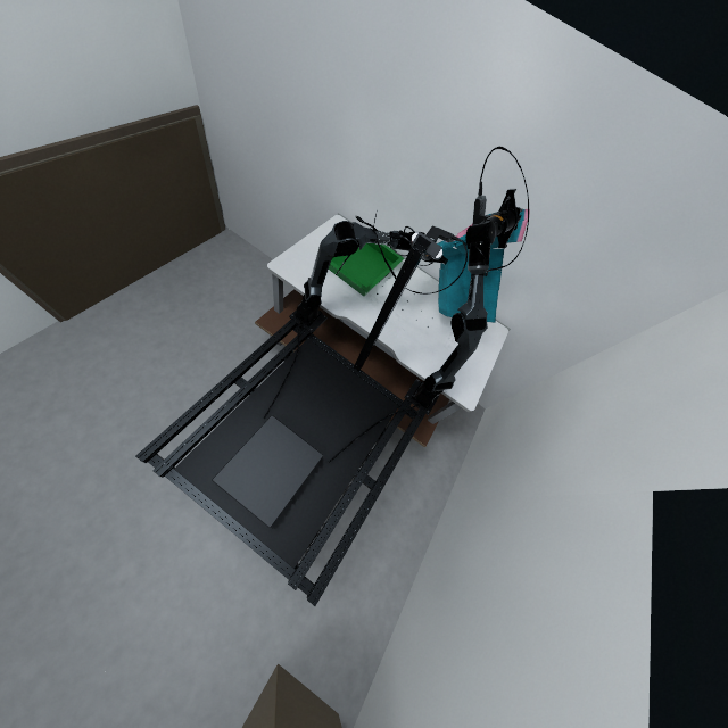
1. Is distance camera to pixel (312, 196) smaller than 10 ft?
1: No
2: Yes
2
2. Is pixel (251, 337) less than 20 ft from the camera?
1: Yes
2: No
1
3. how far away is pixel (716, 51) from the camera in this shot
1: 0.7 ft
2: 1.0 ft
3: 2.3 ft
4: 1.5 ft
3
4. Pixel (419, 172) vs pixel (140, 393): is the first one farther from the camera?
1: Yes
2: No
2
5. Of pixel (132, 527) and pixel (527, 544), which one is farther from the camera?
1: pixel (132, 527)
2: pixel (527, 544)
1
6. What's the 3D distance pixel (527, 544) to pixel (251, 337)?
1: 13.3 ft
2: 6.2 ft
2
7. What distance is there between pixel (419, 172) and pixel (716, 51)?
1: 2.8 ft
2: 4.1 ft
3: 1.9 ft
1
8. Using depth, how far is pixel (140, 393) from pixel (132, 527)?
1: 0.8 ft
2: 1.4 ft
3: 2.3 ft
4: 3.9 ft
3
